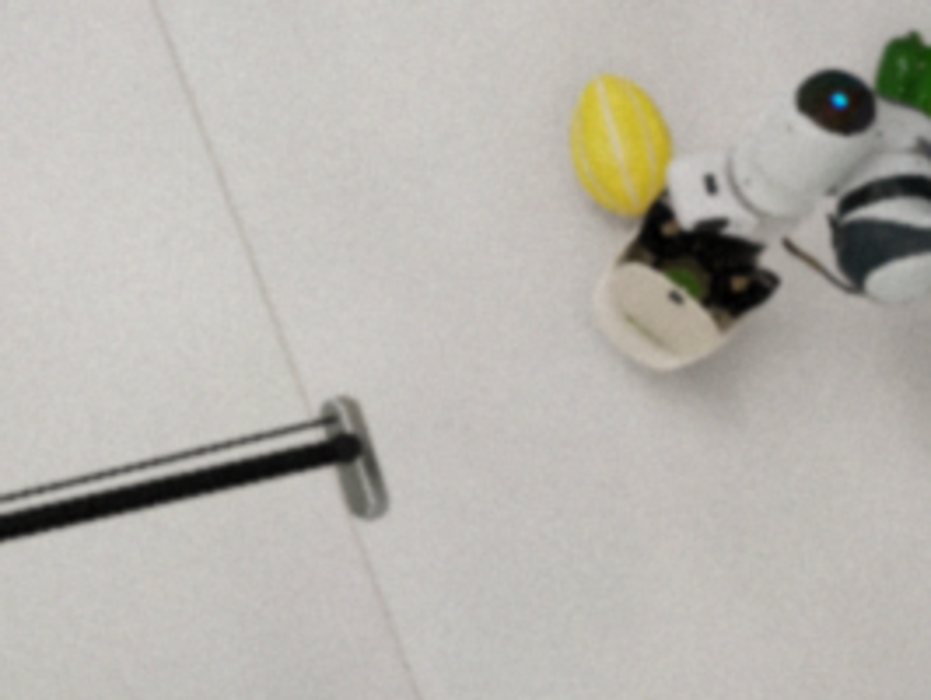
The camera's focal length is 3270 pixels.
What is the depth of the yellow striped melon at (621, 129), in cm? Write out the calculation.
Actual size ≈ 13.3 cm
Opposite edges: (621, 77), (621, 213)
Size in pixels = 213 − 77 = 136 px
Depth = focal length × actual size / size in pixels = 3270 × 13.3 / 136 = 319.8 cm
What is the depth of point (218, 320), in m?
3.12
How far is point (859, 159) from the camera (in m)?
2.89
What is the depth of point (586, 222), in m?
3.21
